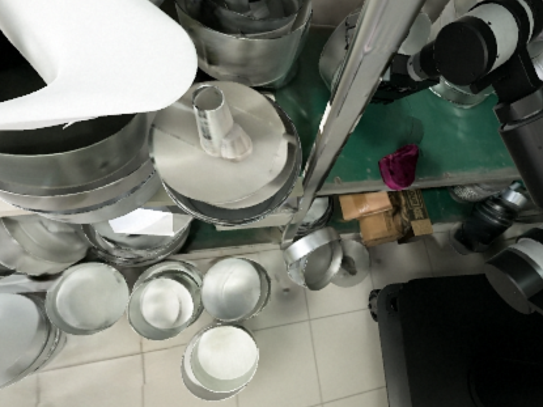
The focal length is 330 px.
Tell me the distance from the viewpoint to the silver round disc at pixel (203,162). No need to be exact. 50 cm.
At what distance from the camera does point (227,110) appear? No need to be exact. 42 cm from the camera.
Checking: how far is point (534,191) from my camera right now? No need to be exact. I'd say 34 cm.
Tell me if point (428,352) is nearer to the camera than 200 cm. Yes.
